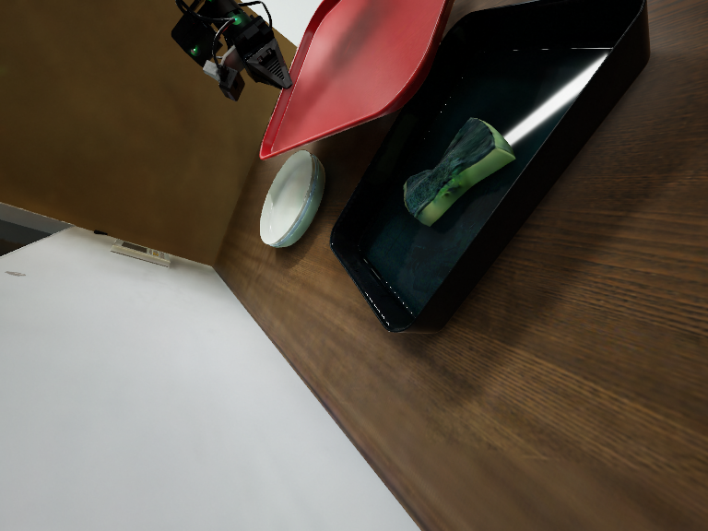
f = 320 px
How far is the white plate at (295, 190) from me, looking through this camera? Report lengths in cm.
60.4 centimetres
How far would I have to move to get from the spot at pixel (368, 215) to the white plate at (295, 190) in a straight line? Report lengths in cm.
26.6 centimetres
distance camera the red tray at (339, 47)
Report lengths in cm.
46.3 centimetres
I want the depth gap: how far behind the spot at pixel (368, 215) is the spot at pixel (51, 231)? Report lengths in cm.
45.0 centimetres
